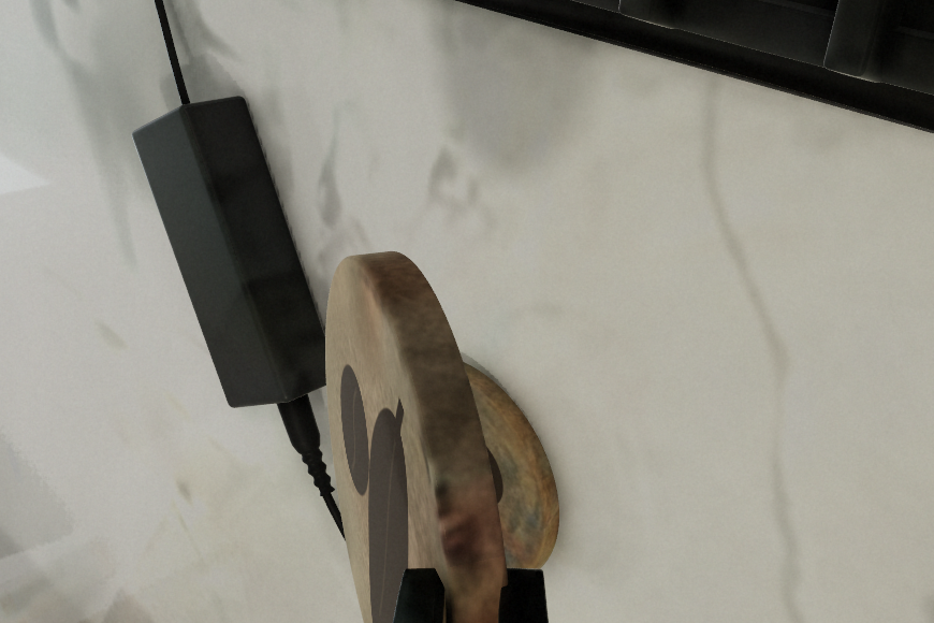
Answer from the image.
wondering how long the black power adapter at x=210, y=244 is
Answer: 12.5 centimeters
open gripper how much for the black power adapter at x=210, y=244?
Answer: 5.2 centimeters
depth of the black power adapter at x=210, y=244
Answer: 42.8 centimeters
